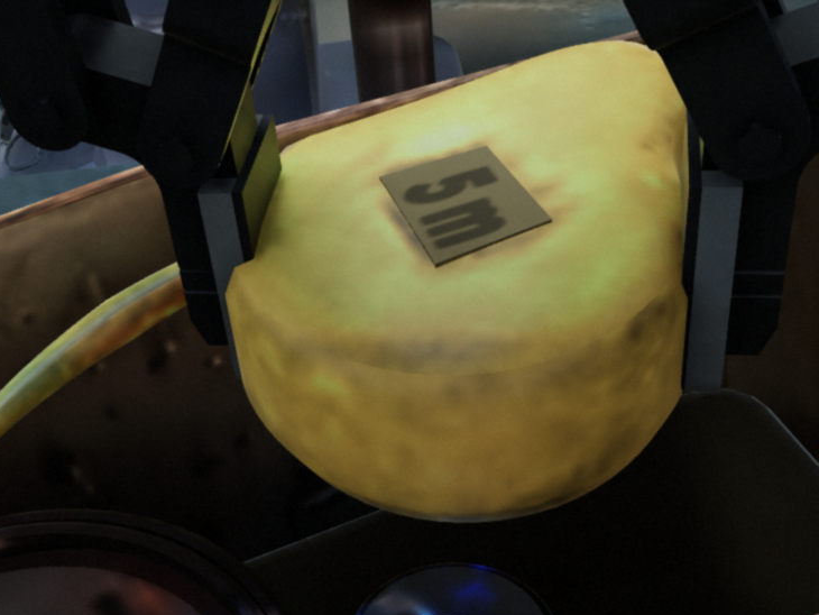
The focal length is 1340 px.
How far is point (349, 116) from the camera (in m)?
0.250
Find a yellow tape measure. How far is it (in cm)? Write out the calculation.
Location: (536, 272)
Opposite edges: (243, 387), (681, 234)
Span in the image = sqrt((681 - 243)^2 + (387 - 234)^2) = 464 px
True span: about 6.6 cm
Distance = focal length * true span / span in the image = 1340 * 6.6 / 464 = 19.1 cm
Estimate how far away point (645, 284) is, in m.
0.179
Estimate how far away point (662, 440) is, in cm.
26.2
